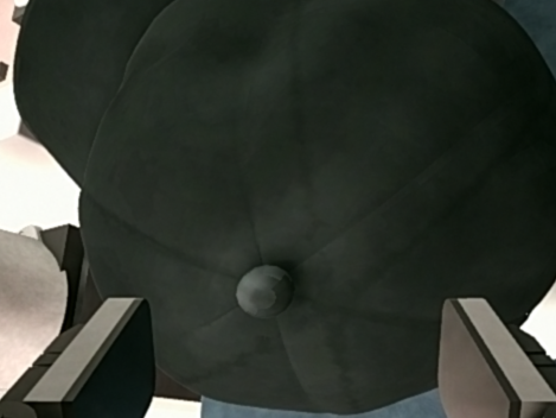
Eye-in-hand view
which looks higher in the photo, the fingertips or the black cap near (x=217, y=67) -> the black cap near (x=217, y=67)
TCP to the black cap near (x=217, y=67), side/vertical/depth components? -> 2.4 centimetres left, 5.0 centimetres up, 7.5 centimetres forward
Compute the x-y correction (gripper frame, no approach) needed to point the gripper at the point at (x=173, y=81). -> 3.6 centimetres left, 4.7 centimetres up
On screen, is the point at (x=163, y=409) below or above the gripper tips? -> below
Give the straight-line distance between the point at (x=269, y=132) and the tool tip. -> 6.6 centimetres
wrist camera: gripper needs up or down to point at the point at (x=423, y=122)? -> up
